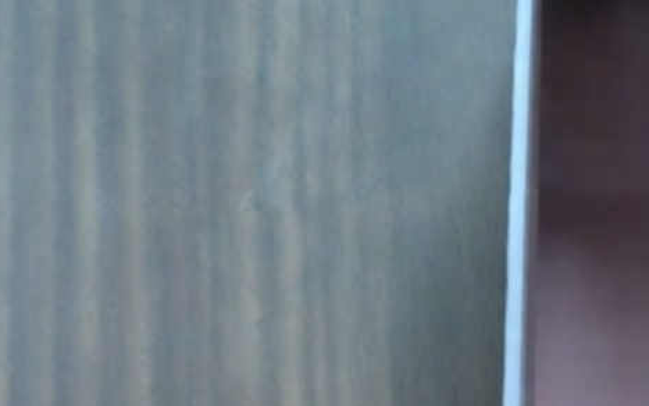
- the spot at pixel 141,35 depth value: 9.9 inches
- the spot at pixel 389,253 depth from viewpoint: 9.2 inches
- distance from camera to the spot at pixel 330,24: 9.7 inches
